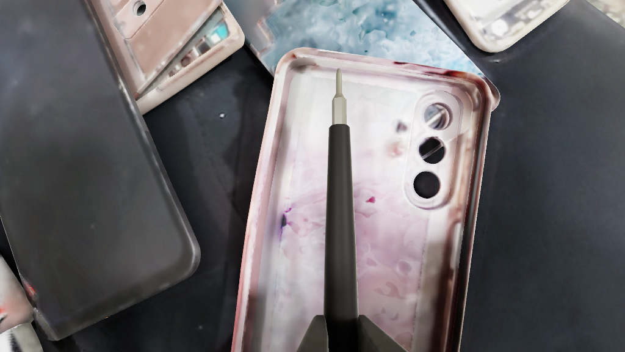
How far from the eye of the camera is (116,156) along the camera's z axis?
96 millimetres

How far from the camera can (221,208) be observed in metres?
0.10

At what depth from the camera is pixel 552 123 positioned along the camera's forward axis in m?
0.12

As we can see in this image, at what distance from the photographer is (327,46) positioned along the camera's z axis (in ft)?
0.37

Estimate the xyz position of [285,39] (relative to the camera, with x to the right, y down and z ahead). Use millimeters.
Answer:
(-12, -62, 115)

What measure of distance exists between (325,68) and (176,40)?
0.196 ft

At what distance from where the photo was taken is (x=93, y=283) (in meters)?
0.10

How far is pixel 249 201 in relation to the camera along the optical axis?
0.354ft

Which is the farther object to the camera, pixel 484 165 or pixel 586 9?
pixel 586 9

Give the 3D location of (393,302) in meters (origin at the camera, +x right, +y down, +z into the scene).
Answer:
(0.032, 0.050, 0.100)

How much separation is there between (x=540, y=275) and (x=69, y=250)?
0.19m

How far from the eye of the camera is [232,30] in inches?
4.08

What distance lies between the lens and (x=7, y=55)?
106 mm

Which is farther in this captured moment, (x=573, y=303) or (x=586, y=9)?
(x=586, y=9)

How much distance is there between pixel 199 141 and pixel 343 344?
9.4 centimetres

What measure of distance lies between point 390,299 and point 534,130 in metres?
0.10
